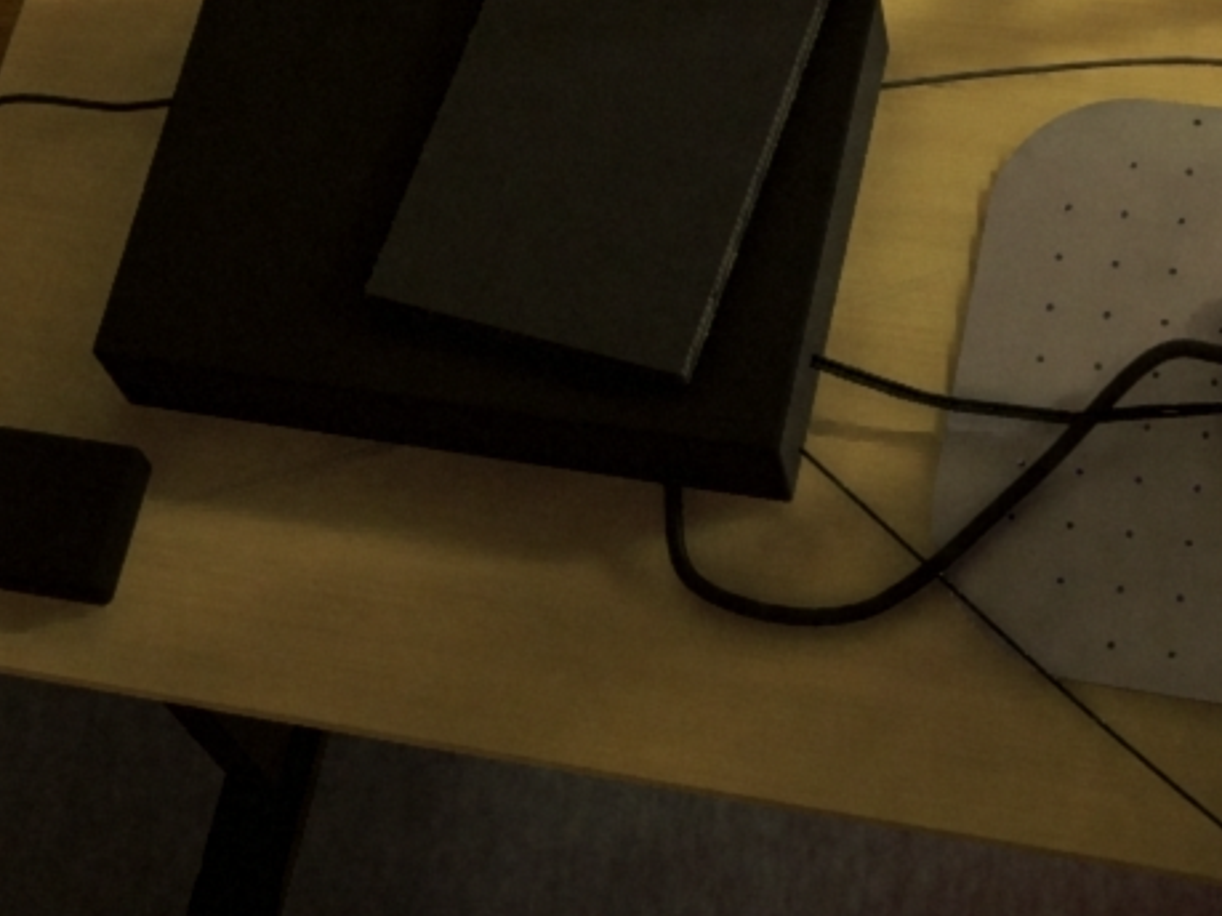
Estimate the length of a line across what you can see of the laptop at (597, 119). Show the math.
True size ≈ 23.5 cm
Endpoints: (455, 67), (764, 180)
Apparent size = √((764 - 455)² + (180 - 67)²) = 329 px
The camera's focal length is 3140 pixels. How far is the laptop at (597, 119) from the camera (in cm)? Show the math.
Distance = focal length × true size / apparent size = 3140 × 23.5 / 329 = 224.3 cm
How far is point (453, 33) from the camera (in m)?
2.199
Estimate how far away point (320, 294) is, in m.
2.125
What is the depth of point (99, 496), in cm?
214.5
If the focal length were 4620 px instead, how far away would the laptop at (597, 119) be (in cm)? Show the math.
Distance = focal length × true size / apparent size = 4620 × 23.5 / 329 = 330.0 cm
